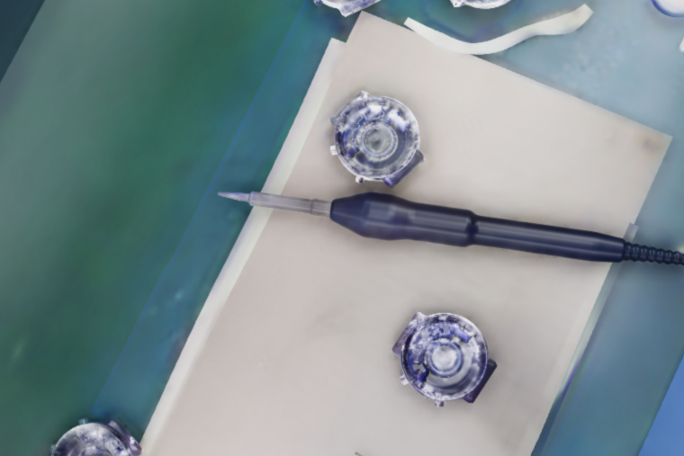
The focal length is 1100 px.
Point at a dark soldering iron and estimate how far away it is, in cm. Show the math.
Pixel: (371, 222)
Opposite edges: (451, 246), (456, 207)
Apparent size = sqrt((456 - 451)^2 + (246 - 207)^2) = 39 px
Actual size ≈ 2.0 cm
Distance = focal length * actual size / apparent size = 1100 * 2.0 / 39 = 56.4 cm
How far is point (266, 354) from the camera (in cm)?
58.0
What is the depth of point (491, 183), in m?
0.58
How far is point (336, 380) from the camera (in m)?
0.57
